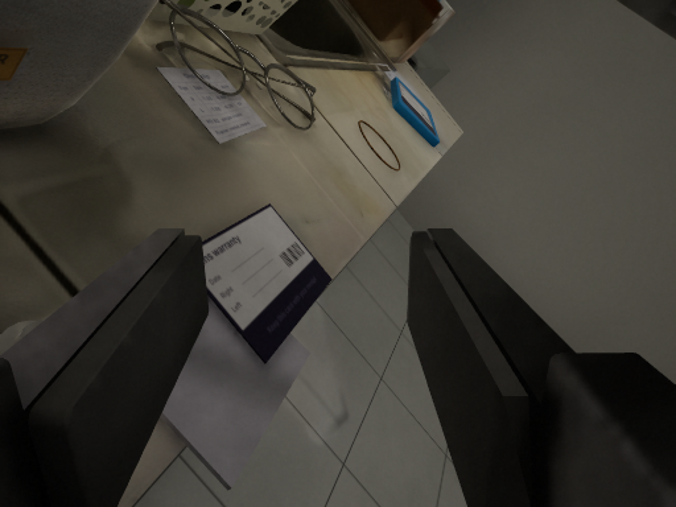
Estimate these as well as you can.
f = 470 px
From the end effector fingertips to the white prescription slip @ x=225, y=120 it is 23.6 centimeters.
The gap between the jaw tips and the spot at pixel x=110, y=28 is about 12.4 centimeters.
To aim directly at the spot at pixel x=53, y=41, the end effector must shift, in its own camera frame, up.
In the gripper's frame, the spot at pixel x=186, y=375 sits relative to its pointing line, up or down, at 6.8 centimeters down.
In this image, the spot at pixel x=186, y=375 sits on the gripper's left.
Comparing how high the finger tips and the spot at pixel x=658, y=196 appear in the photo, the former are lower.
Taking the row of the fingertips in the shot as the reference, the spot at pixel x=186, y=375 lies below it.
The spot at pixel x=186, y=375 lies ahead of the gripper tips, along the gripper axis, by 6.7 centimeters.
